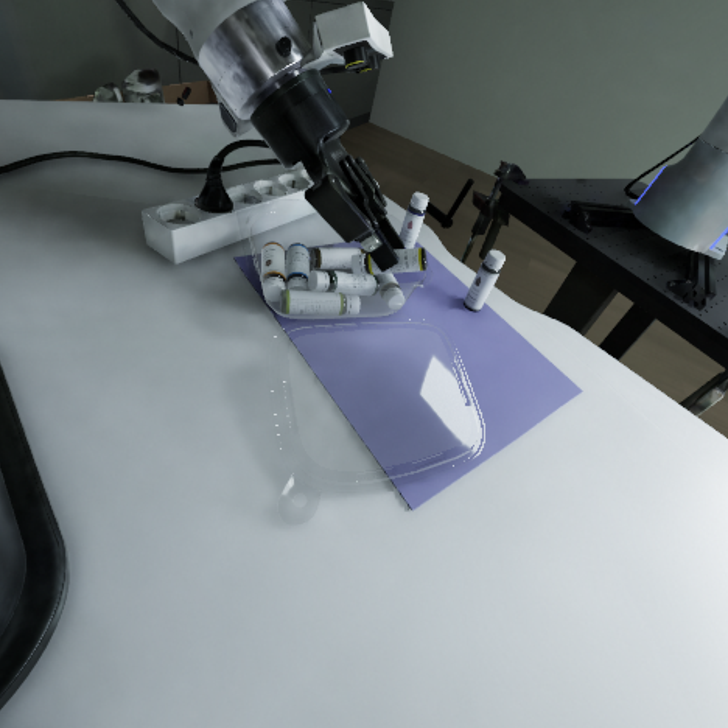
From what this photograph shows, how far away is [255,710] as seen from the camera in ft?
0.74

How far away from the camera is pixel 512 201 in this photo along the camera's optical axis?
0.74 meters

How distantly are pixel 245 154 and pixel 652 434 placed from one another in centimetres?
68.4

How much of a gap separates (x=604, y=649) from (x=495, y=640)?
0.258 ft

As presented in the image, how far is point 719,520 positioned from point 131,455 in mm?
497

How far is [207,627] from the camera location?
24.7 centimetres

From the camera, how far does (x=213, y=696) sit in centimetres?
22.8

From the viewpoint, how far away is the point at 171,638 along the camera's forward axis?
24.1 cm

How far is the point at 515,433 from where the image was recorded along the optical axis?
37.7cm

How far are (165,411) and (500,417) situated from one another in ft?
0.93

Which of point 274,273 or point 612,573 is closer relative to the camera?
point 612,573

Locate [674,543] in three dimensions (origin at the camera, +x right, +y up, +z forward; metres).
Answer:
(0.267, -0.152, 0.333)

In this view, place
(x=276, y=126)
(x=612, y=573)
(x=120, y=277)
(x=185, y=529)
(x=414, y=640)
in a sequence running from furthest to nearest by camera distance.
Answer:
(x=120, y=277) > (x=276, y=126) > (x=612, y=573) > (x=185, y=529) > (x=414, y=640)

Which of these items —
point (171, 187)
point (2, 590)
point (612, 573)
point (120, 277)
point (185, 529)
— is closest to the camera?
point (2, 590)

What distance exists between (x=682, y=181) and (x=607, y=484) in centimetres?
55.3

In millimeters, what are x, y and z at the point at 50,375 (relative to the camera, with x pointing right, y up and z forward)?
(-224, -6, 332)

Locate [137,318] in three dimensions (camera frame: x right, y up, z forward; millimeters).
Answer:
(-193, 43, 385)

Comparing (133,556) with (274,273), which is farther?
(274,273)

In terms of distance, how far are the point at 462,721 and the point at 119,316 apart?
0.39 meters

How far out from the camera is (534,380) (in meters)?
0.43

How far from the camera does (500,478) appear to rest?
0.34 m

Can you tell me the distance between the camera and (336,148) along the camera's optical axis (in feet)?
1.26

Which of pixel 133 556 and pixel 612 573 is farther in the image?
pixel 612 573
